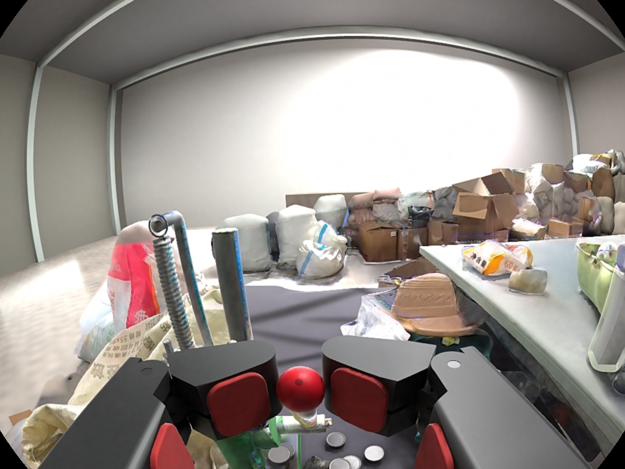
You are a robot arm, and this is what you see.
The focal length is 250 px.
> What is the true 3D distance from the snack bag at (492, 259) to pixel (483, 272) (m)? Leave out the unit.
0.043
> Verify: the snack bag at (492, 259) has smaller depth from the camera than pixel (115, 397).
Nope
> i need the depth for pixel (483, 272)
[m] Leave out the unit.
0.520
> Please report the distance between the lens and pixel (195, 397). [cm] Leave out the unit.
8.6
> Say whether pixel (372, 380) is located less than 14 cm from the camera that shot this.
Yep
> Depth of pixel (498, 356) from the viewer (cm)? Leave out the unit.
47.3
